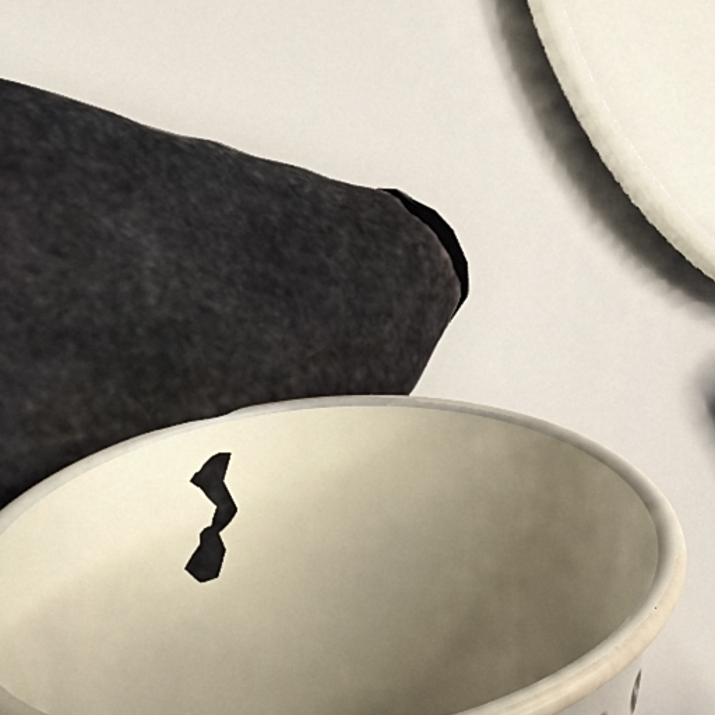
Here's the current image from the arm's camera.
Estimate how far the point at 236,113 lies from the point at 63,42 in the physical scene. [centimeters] 4.1 centimeters
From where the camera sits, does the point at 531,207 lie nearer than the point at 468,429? No
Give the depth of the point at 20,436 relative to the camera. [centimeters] 14.0 centimeters
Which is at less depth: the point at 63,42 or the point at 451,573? The point at 451,573
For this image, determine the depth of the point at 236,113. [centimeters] 21.9 centimeters
